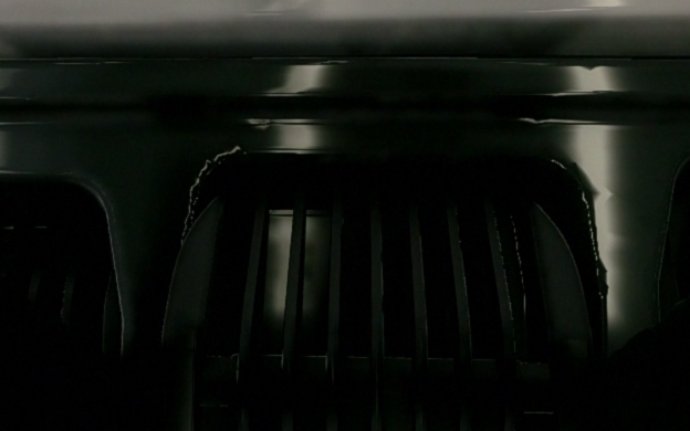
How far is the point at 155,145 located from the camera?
93 millimetres

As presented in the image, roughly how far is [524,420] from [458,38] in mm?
48

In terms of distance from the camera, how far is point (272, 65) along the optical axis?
90mm

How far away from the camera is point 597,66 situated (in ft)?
0.292

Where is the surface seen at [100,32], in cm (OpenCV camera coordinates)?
(-3.1, -2.3, 8.9)

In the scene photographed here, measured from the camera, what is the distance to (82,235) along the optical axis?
0.102 metres

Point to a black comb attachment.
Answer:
(325,422)

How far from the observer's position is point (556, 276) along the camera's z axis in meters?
0.084

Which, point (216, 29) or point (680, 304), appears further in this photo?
point (216, 29)

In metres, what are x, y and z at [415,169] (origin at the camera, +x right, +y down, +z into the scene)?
(0.009, -0.006, 0.095)

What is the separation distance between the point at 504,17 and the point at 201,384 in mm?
56

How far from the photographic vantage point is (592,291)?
9.0 cm

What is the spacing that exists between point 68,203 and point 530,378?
68mm

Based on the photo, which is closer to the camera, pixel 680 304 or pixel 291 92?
pixel 680 304

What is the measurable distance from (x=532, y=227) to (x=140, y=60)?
54 mm

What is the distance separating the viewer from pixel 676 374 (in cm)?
6.1

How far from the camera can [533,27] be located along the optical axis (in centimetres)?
8.9
